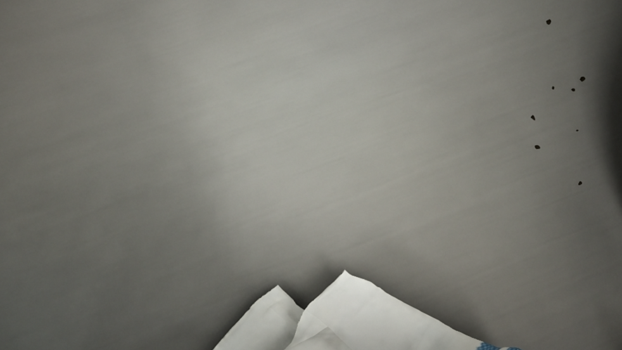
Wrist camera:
Report the depth value at pixel (146,62). I need it in centimeters.
Maybe 38.9 centimetres.

I need to know: is pixel (450,7) over 60 centimetres from the camera? Write 1 for yes and 0 for no.
0

I want to know how far pixel (424,116) is from the camera. I need it in centimeters.
Close to 38.4 centimetres.

Distance of pixel (620,15) from the lens? I need it in centimeters.
Looks like 41.0 centimetres.

Give the depth of pixel (508,184) relative to the camera. I need it in centimeters.
Around 37.2 centimetres.

Camera distance of pixel (5,306)? I need it in centimeters.
Looks like 34.2 centimetres.

Is pixel (445,296) more than 80 centimetres from where the picture was taken? Write 1 for yes and 0 for no.
0

